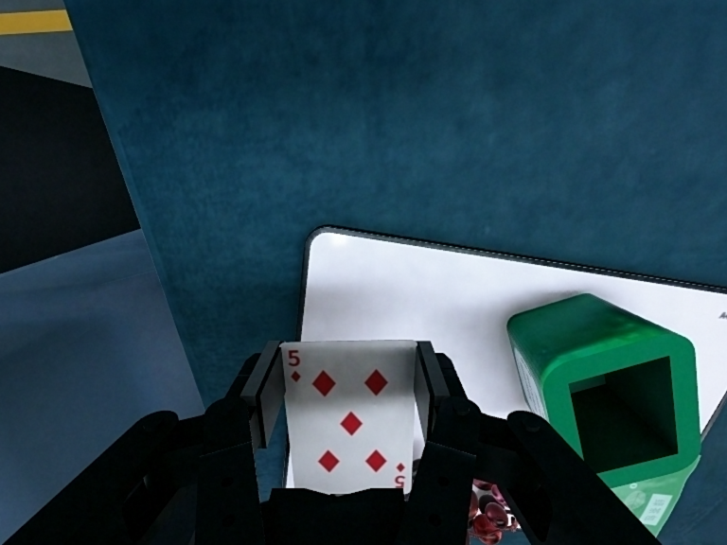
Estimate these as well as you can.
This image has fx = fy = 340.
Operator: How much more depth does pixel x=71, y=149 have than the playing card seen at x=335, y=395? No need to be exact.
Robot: 16 cm
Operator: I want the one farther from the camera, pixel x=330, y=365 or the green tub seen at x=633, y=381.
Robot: The green tub seen at x=633, y=381
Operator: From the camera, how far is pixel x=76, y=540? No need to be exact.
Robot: 7 cm
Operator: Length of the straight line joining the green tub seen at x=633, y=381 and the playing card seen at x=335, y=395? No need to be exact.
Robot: 17 cm
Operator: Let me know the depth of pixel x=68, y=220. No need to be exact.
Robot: 29 cm
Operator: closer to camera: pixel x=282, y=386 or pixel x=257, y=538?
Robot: Pixel x=257, y=538
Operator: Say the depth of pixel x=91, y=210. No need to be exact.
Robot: 32 cm
